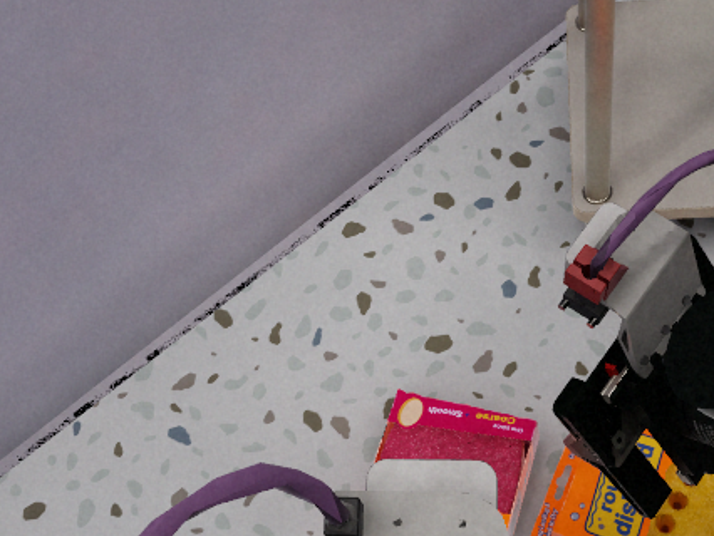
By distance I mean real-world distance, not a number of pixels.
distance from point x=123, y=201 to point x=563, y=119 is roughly 14.9 inches
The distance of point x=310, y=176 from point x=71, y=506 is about 13.1 inches.
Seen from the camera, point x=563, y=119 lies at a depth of 43.5 inches.
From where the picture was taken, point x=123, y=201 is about 38.1 inches away.
